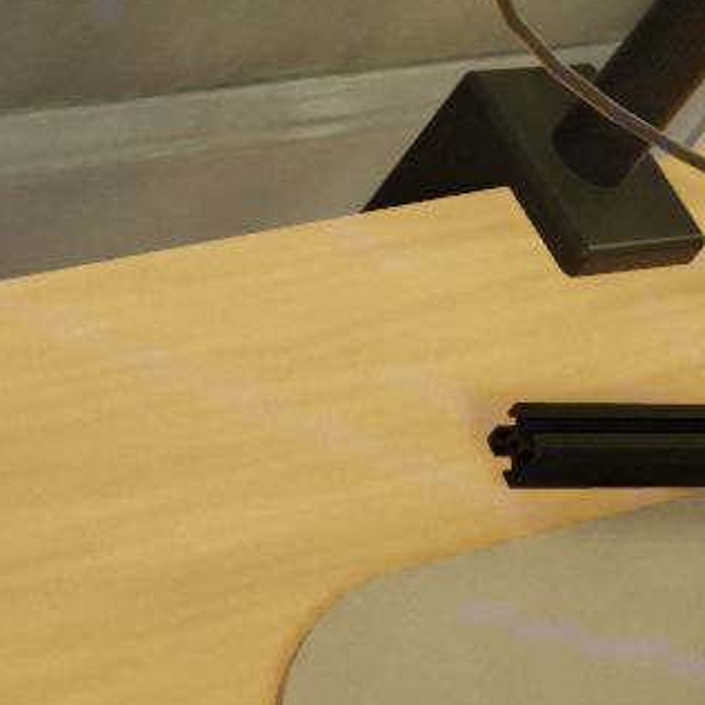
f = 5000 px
Question: I'd like the distance from the camera to the spot at pixel <85, 256>. In feet, please. No need to be exact. Answer in a sentence.
Answer: The camera is separated from the spot at pixel <85, 256> by 9 feet.

Question: Which has the lower depth value, the spot at pixel <85, 118> or the spot at pixel <668, 532>? Answer in a sentence.
Answer: Comparing the spot at pixel <85, 118> and the spot at pixel <668, 532>, the smaller distance from the camera belongs to the spot at pixel <668, 532>.

Question: Which is at a greater distance from the camera, the spot at pixel <107, 185> or the spot at pixel <303, 437>? Answer in a sentence.
Answer: Comparing the spot at pixel <107, 185> with the spot at pixel <303, 437>, the object at greater depth is the spot at pixel <107, 185>.

Question: Give the depth of the spot at pixel <214, 30> relative to the camera. In feet, please. No need to be exact. Answer in a sentence.
Answer: The camera is separated from the spot at pixel <214, 30> by 8 feet.

Question: For this image, determine the depth of the spot at pixel <30, 72>. In feet, please. No need to be exact. Answer in a sentence.
Answer: In camera coordinates, the spot at pixel <30, 72> has a depth of 8 feet.

Question: Distance, the spot at pixel <30, 72> to the spot at pixel <668, 532> in feet? No need to be exact. Answer in a sentence.
Answer: The direct distance between the spot at pixel <30, 72> and the spot at pixel <668, 532> works out to 3 feet.

Question: What's the length of the vector from the spot at pixel <303, 437> to the spot at pixel <214, 30> in feet? No need to be exact. Answer in a sentence.
Answer: Between the spot at pixel <303, 437> and the spot at pixel <214, 30>, the distance is 4 feet.

